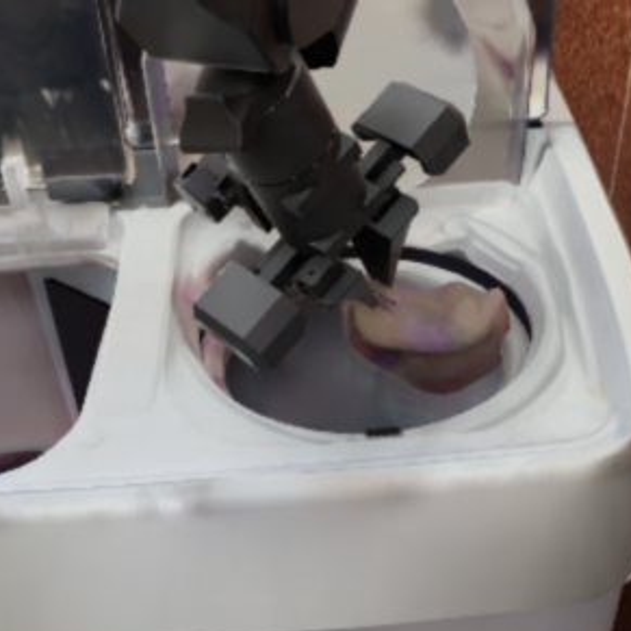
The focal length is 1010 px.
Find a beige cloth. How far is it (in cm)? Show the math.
Pixel: (419, 343)
Edge pixels: (344, 331), (500, 341)
Size in pixels = √((500 − 344)² + (341 − 331)²) = 156 px
True size ≈ 10.5 cm
Depth = focal length × true size ÷ size in pixels = 1010 × 10.5 ÷ 156 = 68.0 cm
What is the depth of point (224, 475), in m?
0.511
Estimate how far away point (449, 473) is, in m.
0.506
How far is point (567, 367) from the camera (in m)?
0.586
